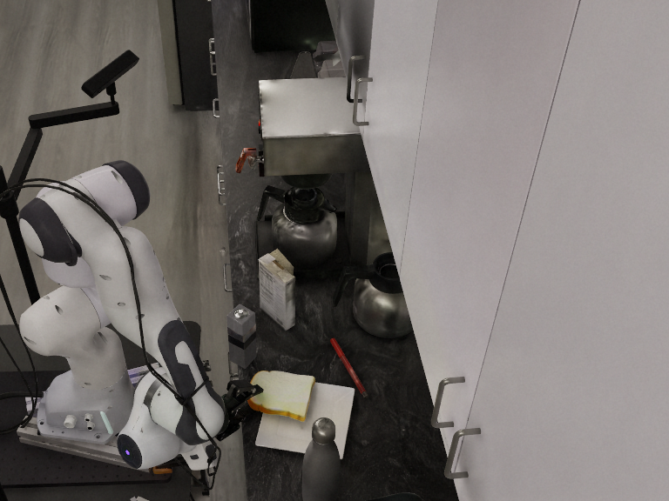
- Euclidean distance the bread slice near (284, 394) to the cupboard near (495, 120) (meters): 1.03
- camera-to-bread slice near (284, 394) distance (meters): 1.81
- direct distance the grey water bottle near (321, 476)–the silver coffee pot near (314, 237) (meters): 0.68
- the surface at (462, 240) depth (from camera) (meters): 1.08
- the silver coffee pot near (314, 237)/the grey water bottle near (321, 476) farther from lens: silver coffee pot
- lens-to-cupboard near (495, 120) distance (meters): 0.93
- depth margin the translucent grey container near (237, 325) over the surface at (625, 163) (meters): 1.17
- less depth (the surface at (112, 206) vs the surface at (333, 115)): surface at (112, 206)
